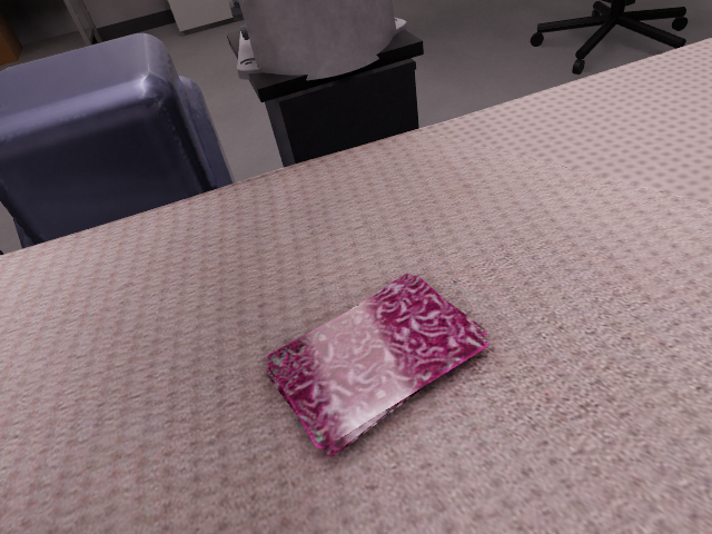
real length of the pink patterned rectangle (meters) = 0.086
true distance the pink card at (x=344, y=439) to the pink patterned rectangle at (x=405, y=358) (meters) = 0.044
the pink card at (x=344, y=439) camera range (meters) = 0.196
